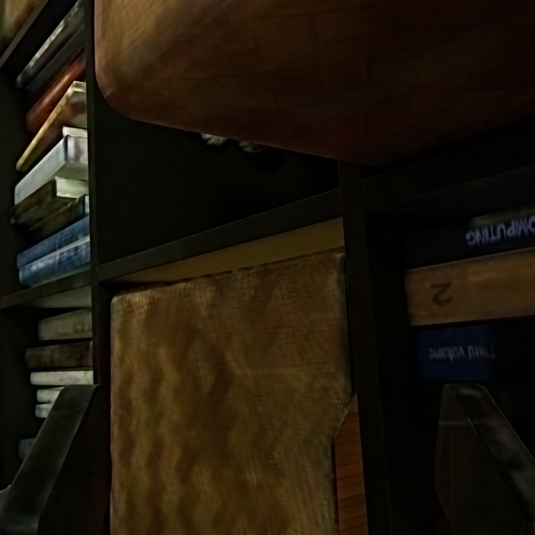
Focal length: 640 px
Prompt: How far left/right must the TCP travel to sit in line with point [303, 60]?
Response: Right 1.4 centimeters.

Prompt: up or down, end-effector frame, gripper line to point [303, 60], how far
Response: Up 6.3 centimeters.

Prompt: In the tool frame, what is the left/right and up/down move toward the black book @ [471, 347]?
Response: Right 10.3 centimeters, down 6.8 centimeters.

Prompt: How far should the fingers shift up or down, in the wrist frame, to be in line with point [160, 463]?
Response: Down 24.6 centimeters.

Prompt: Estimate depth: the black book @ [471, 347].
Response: About 30.3 centimeters.

